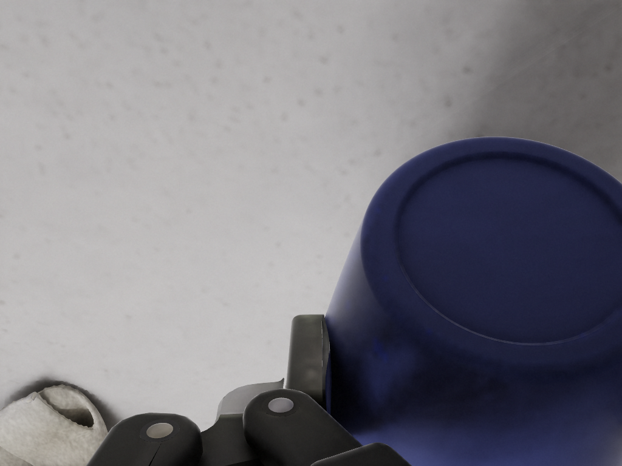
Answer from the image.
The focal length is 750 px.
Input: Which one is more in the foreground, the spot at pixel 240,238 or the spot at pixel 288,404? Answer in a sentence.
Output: Comparing how far the spot at pixel 240,238 and the spot at pixel 288,404 are from the camera, the nearer is the spot at pixel 288,404.
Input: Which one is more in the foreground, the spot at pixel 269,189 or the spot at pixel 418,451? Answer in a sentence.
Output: Comparing how far the spot at pixel 269,189 and the spot at pixel 418,451 are from the camera, the nearer is the spot at pixel 418,451.
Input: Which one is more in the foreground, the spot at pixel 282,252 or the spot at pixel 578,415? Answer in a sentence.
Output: Comparing how far the spot at pixel 282,252 and the spot at pixel 578,415 are from the camera, the nearer is the spot at pixel 578,415.
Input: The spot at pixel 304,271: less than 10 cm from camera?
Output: no
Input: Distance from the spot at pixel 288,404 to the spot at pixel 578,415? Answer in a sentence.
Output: The spot at pixel 288,404 lies at a distance from the spot at pixel 578,415 of about 4.6 cm.
